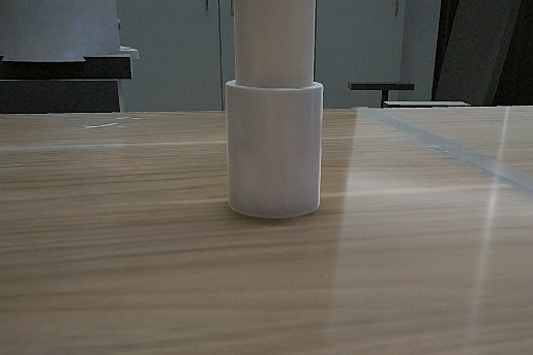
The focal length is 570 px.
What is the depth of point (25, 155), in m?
0.275
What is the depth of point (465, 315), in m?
0.137
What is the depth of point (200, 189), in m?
0.229
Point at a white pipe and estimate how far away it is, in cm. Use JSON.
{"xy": [278, 118], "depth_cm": 18.5}
